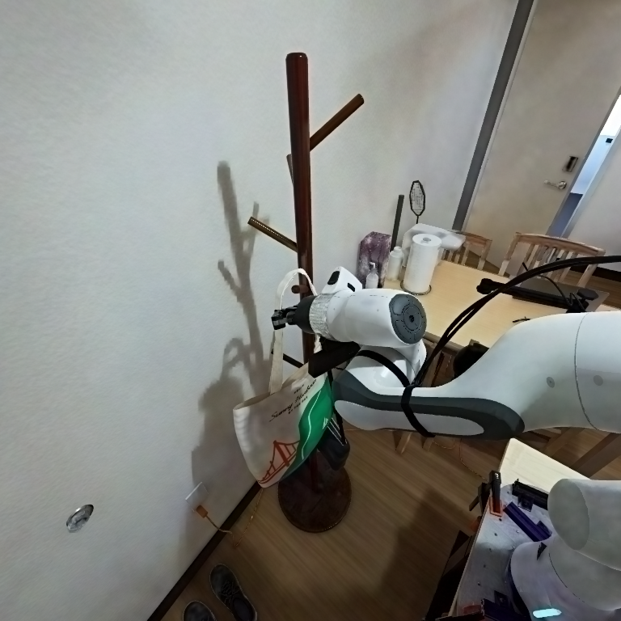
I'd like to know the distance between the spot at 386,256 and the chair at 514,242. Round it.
1.1 m
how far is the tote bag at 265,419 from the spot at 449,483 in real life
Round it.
1.4 m
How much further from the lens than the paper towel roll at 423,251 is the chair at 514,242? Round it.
0.5 m
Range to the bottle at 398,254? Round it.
1.6 m
